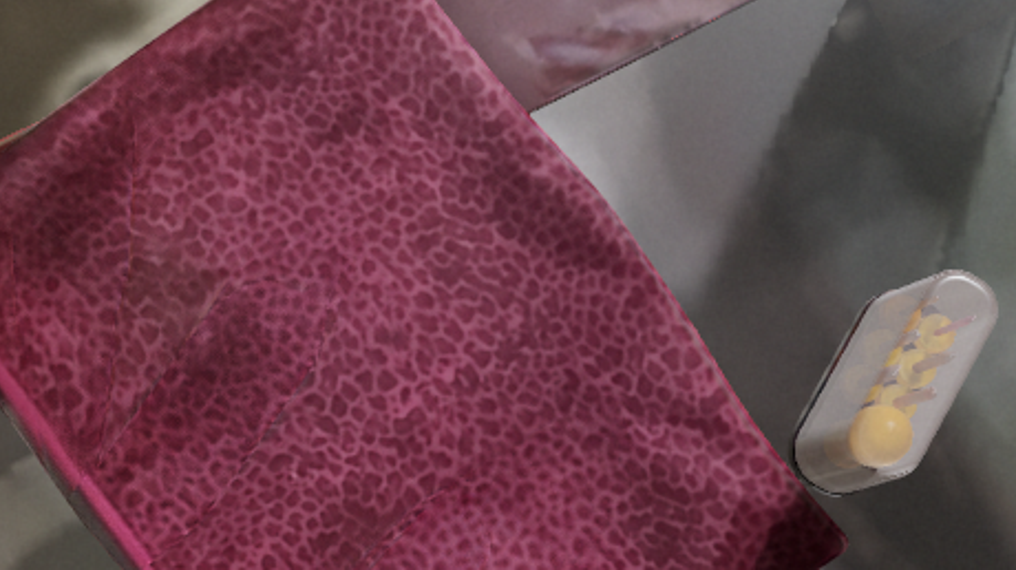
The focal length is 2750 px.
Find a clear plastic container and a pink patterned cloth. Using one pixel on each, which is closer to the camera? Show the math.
Clear plastic container: pixel (875, 431), depth ~ 112.2 cm
Pink patterned cloth: pixel (208, 270), depth ~ 123.7 cm
Comparison: 112.2 < 123.7
Answer: clear plastic container
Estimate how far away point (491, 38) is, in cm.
127.9
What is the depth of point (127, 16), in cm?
206.6
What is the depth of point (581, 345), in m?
1.244
